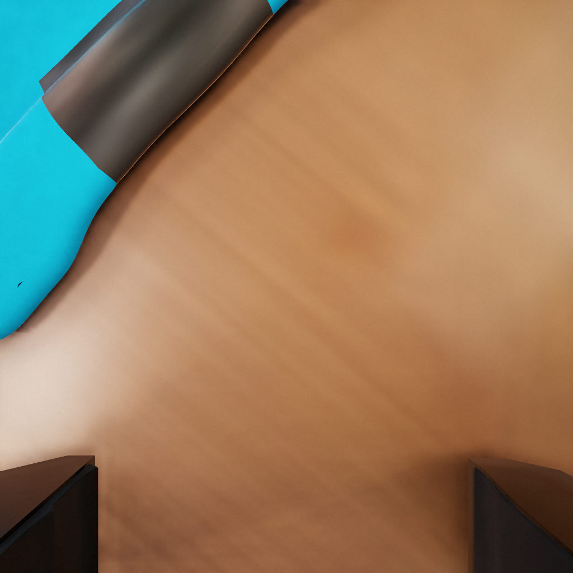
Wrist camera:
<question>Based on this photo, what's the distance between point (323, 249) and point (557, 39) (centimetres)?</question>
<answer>5</answer>
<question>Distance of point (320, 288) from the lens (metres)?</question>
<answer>0.07</answer>
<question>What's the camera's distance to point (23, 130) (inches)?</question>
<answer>3</answer>
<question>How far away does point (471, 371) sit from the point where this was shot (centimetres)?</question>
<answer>7</answer>
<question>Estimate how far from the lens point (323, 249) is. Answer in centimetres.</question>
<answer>7</answer>
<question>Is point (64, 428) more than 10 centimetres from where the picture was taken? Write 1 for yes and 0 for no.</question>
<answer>0</answer>
